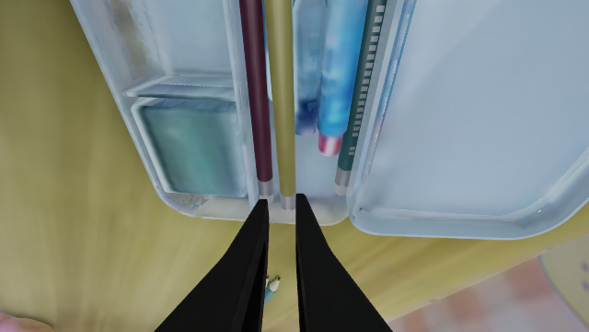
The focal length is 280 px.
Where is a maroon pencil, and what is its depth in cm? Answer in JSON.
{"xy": [249, 22], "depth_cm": 8.4}
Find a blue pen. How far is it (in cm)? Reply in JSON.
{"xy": [339, 56], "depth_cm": 8.4}
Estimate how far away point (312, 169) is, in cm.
13.1
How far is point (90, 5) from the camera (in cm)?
8.0
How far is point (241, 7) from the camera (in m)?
0.08
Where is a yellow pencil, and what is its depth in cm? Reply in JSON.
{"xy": [286, 134], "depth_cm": 10.1}
